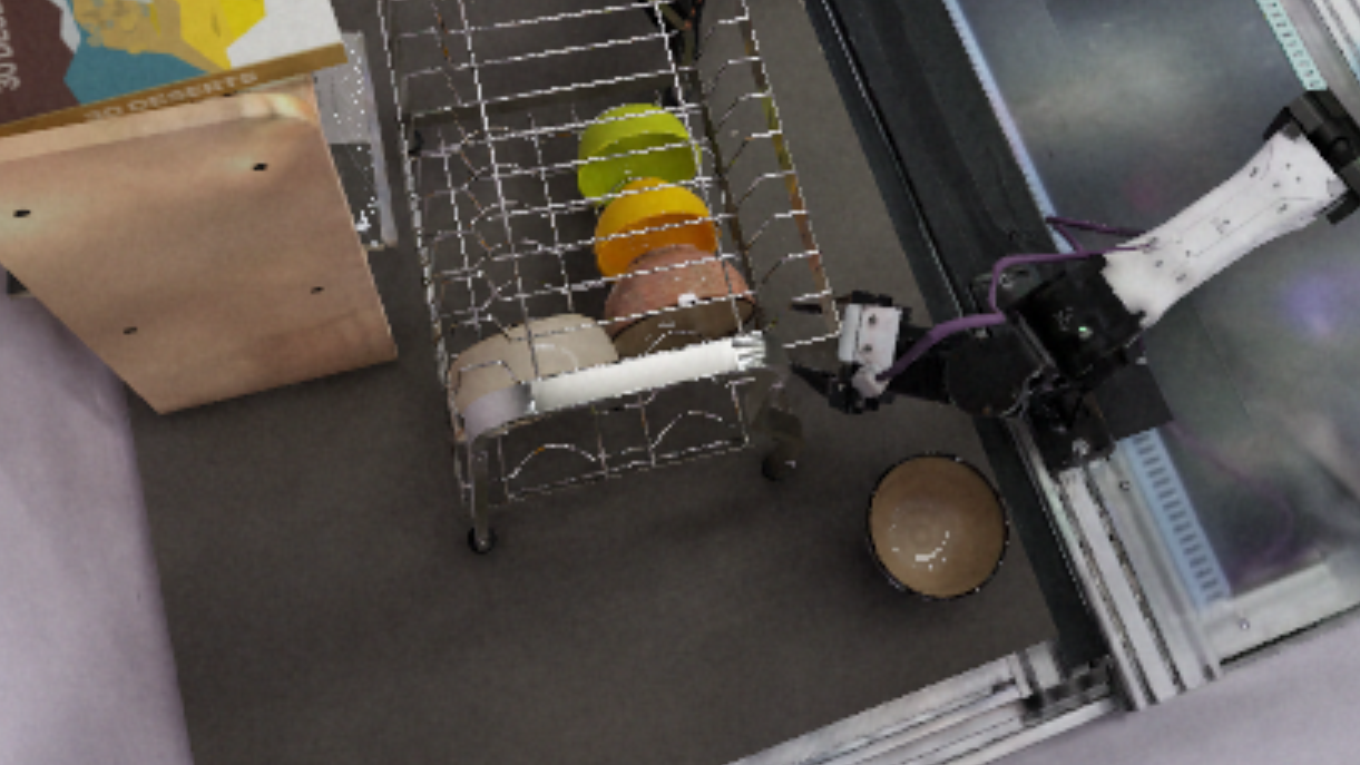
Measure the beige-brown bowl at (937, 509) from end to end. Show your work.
Real size: about 12.5 cm
Endpoints: (937, 451), (937, 600)
Size in pixels = 600 - 451 = 149 px
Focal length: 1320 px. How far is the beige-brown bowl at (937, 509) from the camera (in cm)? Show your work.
Depth = focal length * real size / size in pixels = 1320 * 12.5 / 149 = 110.7 cm
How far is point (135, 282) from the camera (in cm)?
87.0
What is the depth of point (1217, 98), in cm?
140.2
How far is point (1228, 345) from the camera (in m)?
1.29
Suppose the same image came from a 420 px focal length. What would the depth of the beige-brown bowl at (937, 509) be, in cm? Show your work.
Depth = focal length * real size / size in pixels = 420 * 12.5 / 149 = 35.2 cm
